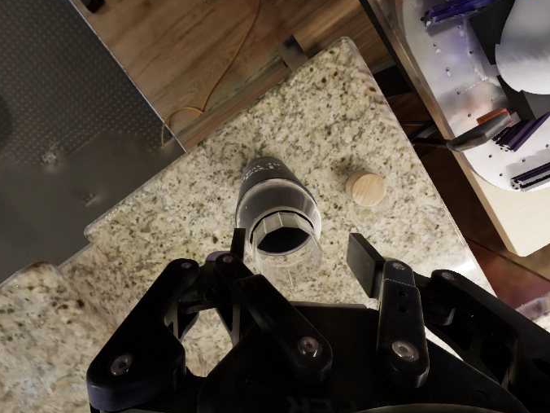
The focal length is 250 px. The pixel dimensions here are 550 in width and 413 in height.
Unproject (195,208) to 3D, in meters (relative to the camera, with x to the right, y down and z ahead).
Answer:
(-0.126, 0.000, 0.375)

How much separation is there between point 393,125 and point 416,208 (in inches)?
5.34

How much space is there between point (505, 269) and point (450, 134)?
1.275 feet

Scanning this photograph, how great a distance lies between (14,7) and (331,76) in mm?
1562

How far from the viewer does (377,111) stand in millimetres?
357

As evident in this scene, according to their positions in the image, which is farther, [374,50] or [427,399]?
[374,50]

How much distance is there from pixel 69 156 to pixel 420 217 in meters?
1.506

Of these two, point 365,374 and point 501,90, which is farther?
point 501,90

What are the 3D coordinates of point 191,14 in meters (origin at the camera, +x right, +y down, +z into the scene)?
(-0.387, -0.878, 1.026)

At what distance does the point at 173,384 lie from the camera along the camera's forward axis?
6.8 centimetres

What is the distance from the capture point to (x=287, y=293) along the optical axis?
0.437 m

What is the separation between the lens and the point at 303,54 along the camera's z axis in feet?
3.368

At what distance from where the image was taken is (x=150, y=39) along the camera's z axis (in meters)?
1.038

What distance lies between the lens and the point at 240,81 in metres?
1.139

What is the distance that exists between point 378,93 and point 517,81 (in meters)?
0.184

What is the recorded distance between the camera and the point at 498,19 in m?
0.337

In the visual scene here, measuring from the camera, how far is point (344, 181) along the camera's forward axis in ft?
1.262

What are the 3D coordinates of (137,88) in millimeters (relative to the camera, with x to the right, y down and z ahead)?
(-674, -577, 1097)

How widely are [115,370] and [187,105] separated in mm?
1276

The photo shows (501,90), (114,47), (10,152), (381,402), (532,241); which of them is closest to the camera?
(381,402)

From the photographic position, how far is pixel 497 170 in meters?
0.451

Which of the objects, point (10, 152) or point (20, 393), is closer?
point (20, 393)

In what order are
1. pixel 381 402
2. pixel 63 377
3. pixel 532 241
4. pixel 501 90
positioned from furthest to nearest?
pixel 532 241 > pixel 501 90 > pixel 63 377 > pixel 381 402
